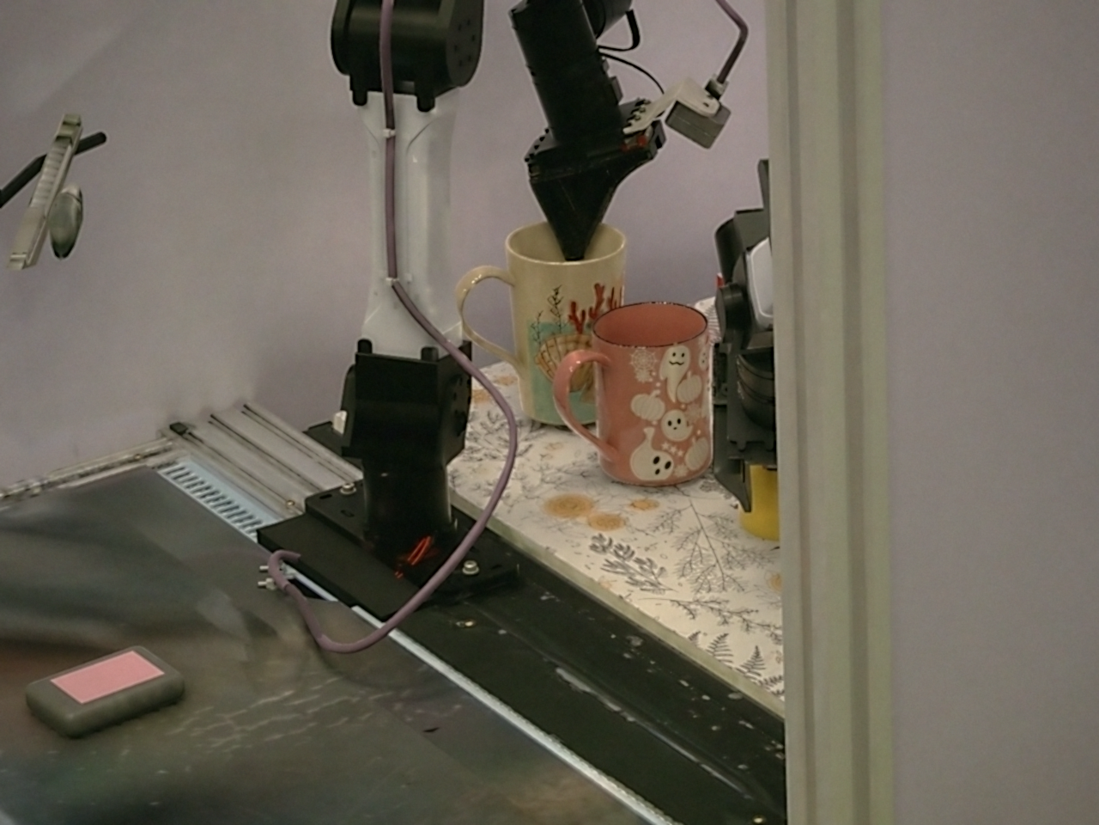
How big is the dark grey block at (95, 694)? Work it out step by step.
Real size ≈ 9.8 cm
Edge pixels: (37, 715), (172, 667)
Size in the image = sqrt((172 - 37)^2 + (715 - 667)^2) = 143 px
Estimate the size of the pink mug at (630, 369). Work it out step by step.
Real size ≈ 14.0 cm
Edge pixels: (629, 304), (634, 486)
Size in the image = sqrt((634 - 629)^2 + (486 - 304)^2) = 182 px
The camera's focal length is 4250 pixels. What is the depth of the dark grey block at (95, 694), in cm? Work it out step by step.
Depth = focal length * real size / size in the image = 4250 * 9.8 / 143 = 291.3 cm
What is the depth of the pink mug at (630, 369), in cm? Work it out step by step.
Depth = focal length * real size / size in the image = 4250 * 14.0 / 182 = 326.9 cm
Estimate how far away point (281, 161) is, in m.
3.333
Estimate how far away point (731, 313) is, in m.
2.859
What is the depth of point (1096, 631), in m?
2.204
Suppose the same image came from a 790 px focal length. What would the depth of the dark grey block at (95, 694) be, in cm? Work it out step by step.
Depth = focal length * real size / size in the image = 790 * 9.8 / 143 = 54.1 cm
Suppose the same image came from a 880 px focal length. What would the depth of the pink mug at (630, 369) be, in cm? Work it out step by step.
Depth = focal length * real size / size in the image = 880 * 14.0 / 182 = 67.7 cm
